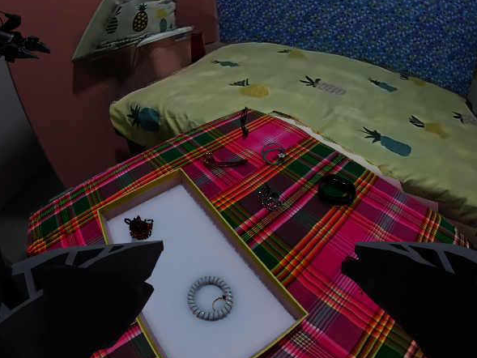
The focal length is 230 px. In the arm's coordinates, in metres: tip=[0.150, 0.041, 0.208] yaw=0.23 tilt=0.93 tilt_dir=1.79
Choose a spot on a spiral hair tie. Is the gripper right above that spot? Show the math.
Spiral hair tie: pixel (219, 313)
Where the gripper would land: (251, 332)
Error right in the picture ≈ -0.034 m
Error up in the picture ≈ 0.020 m
Picture right, in the arm's axes = (cos(yaw), sin(yaw)) = (cos(0.23), sin(0.23)) = (0.974, 0.228)
Picture up, in the arm's axes = (-sin(yaw), cos(yaw)) = (-0.228, 0.974)
Move = error right * picture right + error up * picture up = -0.034 * (0.974, 0.228) + 0.020 * (-0.228, 0.974) = (-0.038, 0.012) m
Target = tip + move = (0.150, 0.041) + (-0.038, 0.012) = (0.112, 0.053) m
Length of the move = sqrt((-0.038)^2 + 0.012^2) = 0.040 m
Lined up (within 0.02 m)? 0.040 >= 0.02, so no
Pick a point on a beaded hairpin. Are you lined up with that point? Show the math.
Beaded hairpin: pixel (271, 199)
Where the gripper would land: (251, 332)
Error right in the picture ≈ 0.033 m
Error up in the picture ≈ 0.200 m
Picture right, in the arm's axes = (cos(yaw), sin(yaw)) = (cos(0.23), sin(0.23)) = (0.974, 0.228)
Picture up, in the arm's axes = (-sin(yaw), cos(yaw)) = (-0.228, 0.974)
Move = error right * picture right + error up * picture up = 0.033 * (0.974, 0.228) + 0.200 * (-0.228, 0.974) = (-0.013, 0.202) m
Target = tip + move = (0.150, 0.041) + (-0.013, 0.202) = (0.137, 0.243) m
Length of the move = sqrt((-0.013)^2 + 0.202^2) = 0.202 m
Lined up (within 0.02 m)? 0.202 >= 0.02, so no
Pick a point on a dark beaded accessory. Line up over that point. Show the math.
Dark beaded accessory: pixel (138, 224)
Where the gripper would land: (251, 332)
Error right in the picture ≈ -0.162 m
Error up in the picture ≈ 0.132 m
Picture right, in the arm's axes = (cos(yaw), sin(yaw)) = (cos(0.23), sin(0.23)) = (0.974, 0.228)
Picture up, in the arm's axes = (-sin(yaw), cos(yaw)) = (-0.228, 0.974)
Move = error right * picture right + error up * picture up = -0.162 * (0.974, 0.228) + 0.132 * (-0.228, 0.974) = (-0.188, 0.092) m
Target = tip + move = (0.150, 0.041) + (-0.188, 0.092) = (-0.038, 0.133) m
Length of the move = sqrt((-0.188)^2 + 0.092^2) = 0.209 m
Lined up before the move (within 0.02 m)? 0.209 >= 0.02, so no
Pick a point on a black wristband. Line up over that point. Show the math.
Black wristband: pixel (342, 185)
Where the gripper would land: (251, 332)
Error right in the picture ≈ 0.156 m
Error up in the picture ≈ 0.220 m
Picture right, in the arm's axes = (cos(yaw), sin(yaw)) = (cos(0.23), sin(0.23)) = (0.974, 0.228)
Picture up, in the arm's axes = (-sin(yaw), cos(yaw)) = (-0.228, 0.974)
Move = error right * picture right + error up * picture up = 0.156 * (0.974, 0.228) + 0.220 * (-0.228, 0.974) = (0.102, 0.250) m
Target = tip + move = (0.150, 0.041) + (0.102, 0.250) = (0.252, 0.291) m
Length of the move = sqrt(0.102^2 + 0.250^2) = 0.270 m
Lined up before the move (within 0.02 m)? 0.270 >= 0.02, so no
